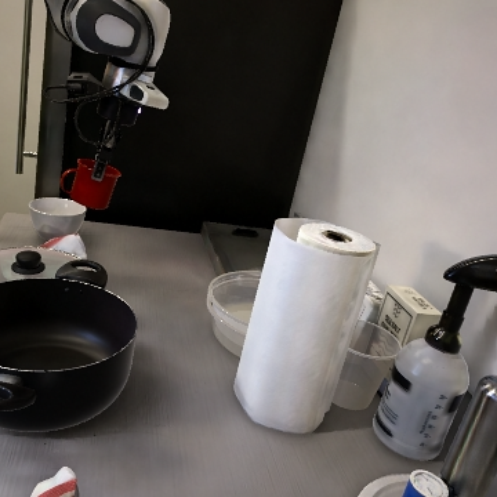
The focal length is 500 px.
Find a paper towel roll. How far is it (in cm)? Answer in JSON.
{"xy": [326, 301], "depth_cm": 63.9}
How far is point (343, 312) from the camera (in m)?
0.651
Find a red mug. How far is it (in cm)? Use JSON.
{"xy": [91, 191], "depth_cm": 101.6}
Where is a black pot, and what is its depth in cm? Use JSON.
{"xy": [14, 345], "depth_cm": 77.7}
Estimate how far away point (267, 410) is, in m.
0.708
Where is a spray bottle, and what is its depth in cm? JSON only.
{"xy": [414, 385], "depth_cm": 67.9}
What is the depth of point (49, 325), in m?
0.814
